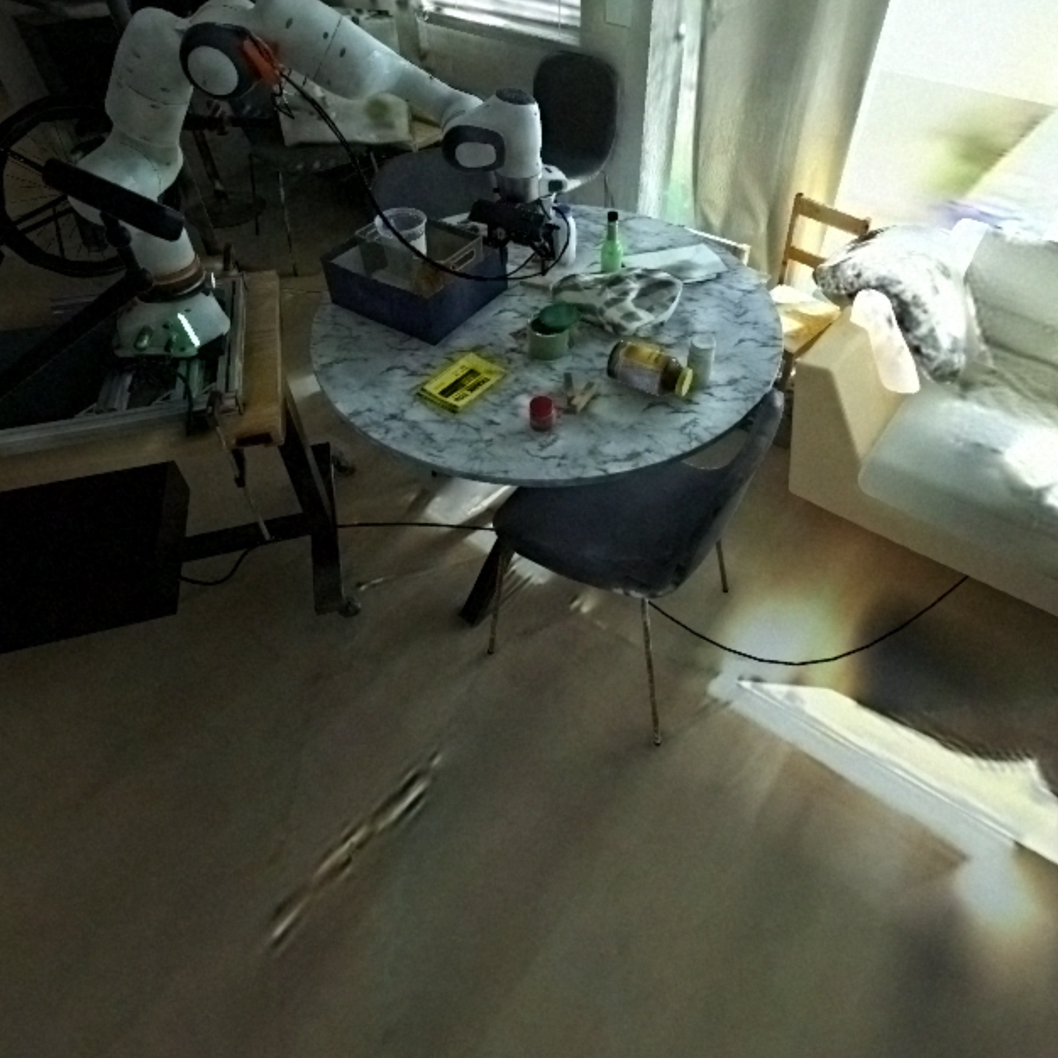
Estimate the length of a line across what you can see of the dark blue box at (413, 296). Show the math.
Real span ≈ 34.0 cm
Edge pixels: (323, 269), (473, 314)
Span in the image = √((473 − 323)² + (314 − 269)²) = 157 px
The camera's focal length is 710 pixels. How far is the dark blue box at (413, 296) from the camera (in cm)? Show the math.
Depth = focal length × real span ÷ span in the image = 710 × 34.0 ÷ 157 = 153.8 cm
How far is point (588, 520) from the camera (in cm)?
154.8
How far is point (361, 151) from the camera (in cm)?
295.8
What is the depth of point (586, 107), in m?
2.779
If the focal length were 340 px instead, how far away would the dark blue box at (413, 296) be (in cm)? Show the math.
Depth = focal length × real span ÷ span in the image = 340 × 34.0 ÷ 157 = 73.6 cm
